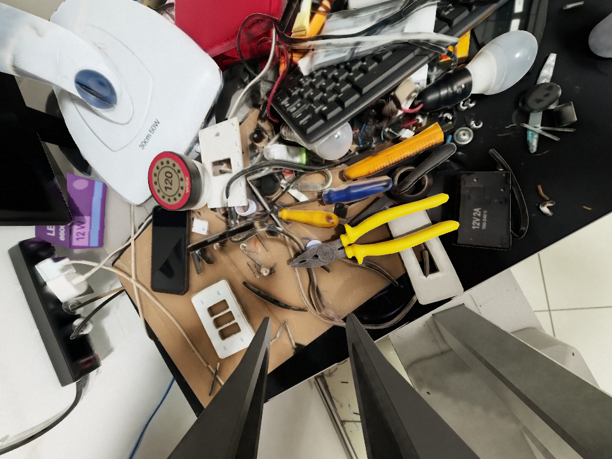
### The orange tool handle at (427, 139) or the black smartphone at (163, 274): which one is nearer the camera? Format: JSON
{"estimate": "orange tool handle"}

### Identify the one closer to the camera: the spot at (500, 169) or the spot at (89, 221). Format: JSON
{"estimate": "spot at (500, 169)"}

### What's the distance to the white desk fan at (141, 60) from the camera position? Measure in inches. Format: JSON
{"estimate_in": 10.2}

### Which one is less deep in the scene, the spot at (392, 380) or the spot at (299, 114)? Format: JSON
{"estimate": "spot at (392, 380)"}

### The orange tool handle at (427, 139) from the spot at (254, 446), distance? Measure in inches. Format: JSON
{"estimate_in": 12.4}

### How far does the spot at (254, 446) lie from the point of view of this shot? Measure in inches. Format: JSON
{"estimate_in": 3.2}

